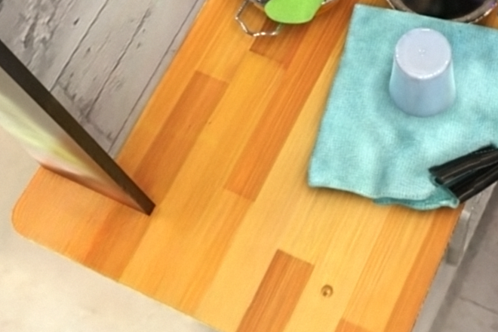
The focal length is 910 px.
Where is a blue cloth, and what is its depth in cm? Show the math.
Location: (372, 124)
Endpoints: (414, 208), (448, 21)
Apparent size = √((448 - 414)² + (208 - 21)²) = 190 px
Real size ≈ 14.5 cm
Depth = focal length × real size / apparent size = 910 × 14.5 / 190 = 69.4 cm
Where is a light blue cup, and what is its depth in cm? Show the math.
Location: (422, 52)
Endpoints: (391, 72), (453, 72)
Apparent size = 453 - 391 = 62 px
Real size ≈ 4.3 cm
Depth = focal length × real size / apparent size = 910 × 4.3 / 62 = 63.1 cm
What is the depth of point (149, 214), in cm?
64.4
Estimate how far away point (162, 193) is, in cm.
65.2
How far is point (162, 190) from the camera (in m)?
0.653
